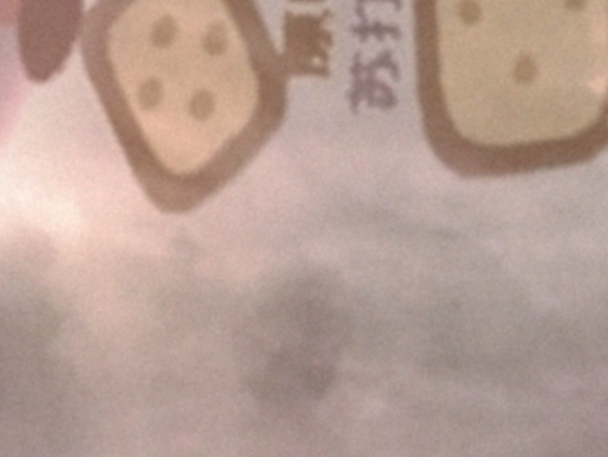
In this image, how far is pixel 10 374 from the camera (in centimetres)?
12.5

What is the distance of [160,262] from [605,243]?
0.149ft

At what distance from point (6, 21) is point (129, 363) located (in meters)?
0.037

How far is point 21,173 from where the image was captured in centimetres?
12.2

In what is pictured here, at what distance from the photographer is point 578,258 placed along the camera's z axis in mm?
124

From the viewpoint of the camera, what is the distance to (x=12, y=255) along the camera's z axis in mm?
122

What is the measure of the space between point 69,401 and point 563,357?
0.169ft

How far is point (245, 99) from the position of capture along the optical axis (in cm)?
12.4

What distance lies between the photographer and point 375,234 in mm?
123

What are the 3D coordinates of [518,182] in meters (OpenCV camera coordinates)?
(0.022, -0.005, 0.124)

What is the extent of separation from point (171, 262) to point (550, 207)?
0.128 feet

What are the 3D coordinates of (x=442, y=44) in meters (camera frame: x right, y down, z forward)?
(0.014, -0.019, 0.126)

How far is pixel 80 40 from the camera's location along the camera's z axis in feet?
0.409

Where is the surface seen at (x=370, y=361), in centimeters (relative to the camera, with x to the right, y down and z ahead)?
(0.7, 1.3, 12.3)

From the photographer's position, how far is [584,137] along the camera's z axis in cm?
12.6

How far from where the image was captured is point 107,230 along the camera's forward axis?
0.123 m
